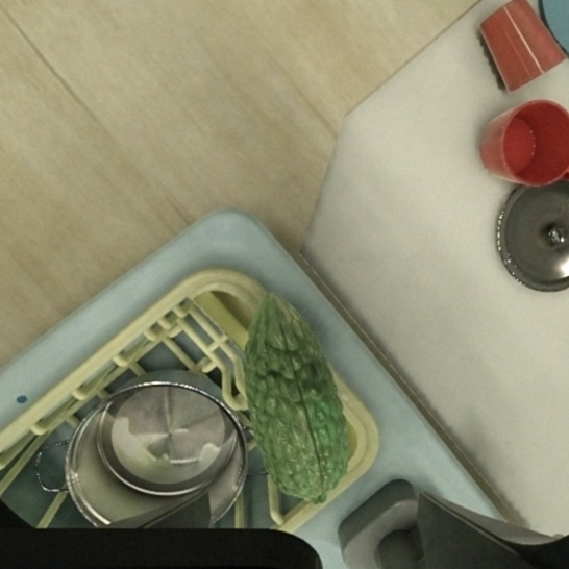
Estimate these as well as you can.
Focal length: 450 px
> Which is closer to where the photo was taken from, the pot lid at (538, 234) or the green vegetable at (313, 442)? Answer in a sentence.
The green vegetable is in front.
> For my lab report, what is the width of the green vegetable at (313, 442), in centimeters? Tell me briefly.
About 4.0 centimetres across.
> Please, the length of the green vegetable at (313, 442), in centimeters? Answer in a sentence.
It's about 10.2 centimetres long.
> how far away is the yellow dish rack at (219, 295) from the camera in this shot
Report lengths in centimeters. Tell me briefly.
About 26.1 centimetres from the camera.
